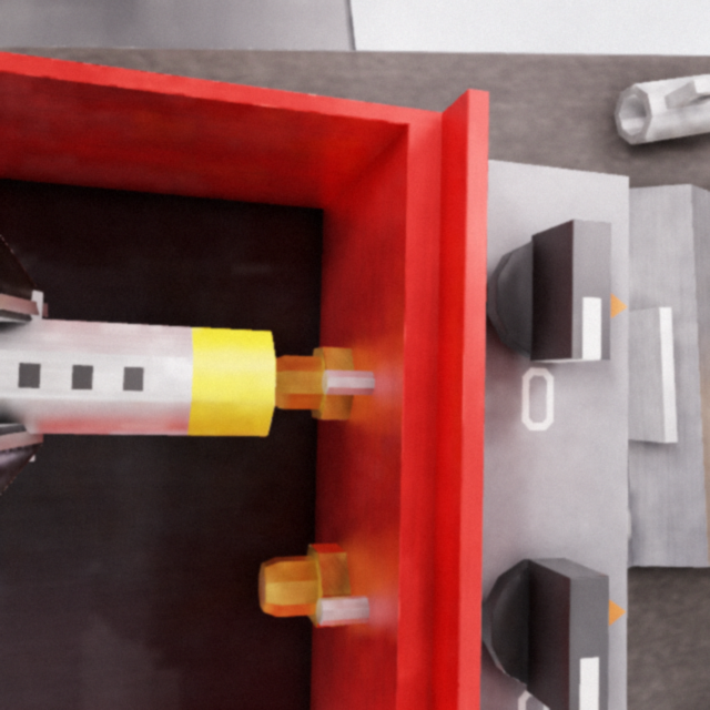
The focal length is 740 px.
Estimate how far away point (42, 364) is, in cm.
14.8
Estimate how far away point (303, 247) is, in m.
0.241
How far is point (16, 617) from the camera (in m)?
0.212
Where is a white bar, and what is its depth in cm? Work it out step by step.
Position in the image: (148, 369)
Edges: (136, 434), (138, 324)
Size in the image = √((138 − 136)² + (434 − 324)²) = 110 px
Real size ≈ 2.4 cm
Depth = focal length × real size / size in the image = 740 × 2.4 / 110 = 16.1 cm
